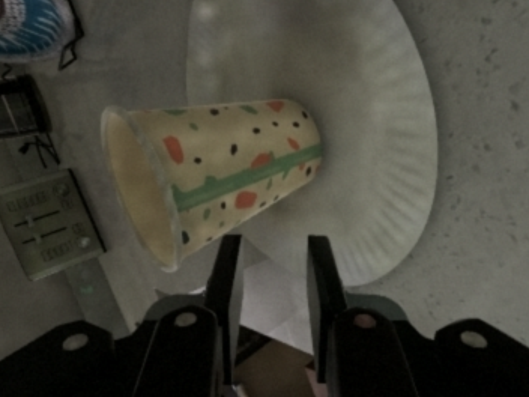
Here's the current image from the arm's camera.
Could you tell me how long the patterned paper cup at 205,176 is in the real world? Tell me briefly.

It's about 4.8 inches long.

Let's figure out how wide the patterned paper cup at 205,176 is. Tell me briefly.

About 2.9 inches, judging by the image.

How far is the patterned paper cup at 205,176 from where the picture was taken? Tell me briefly.

Its depth is about 6.8 inches.

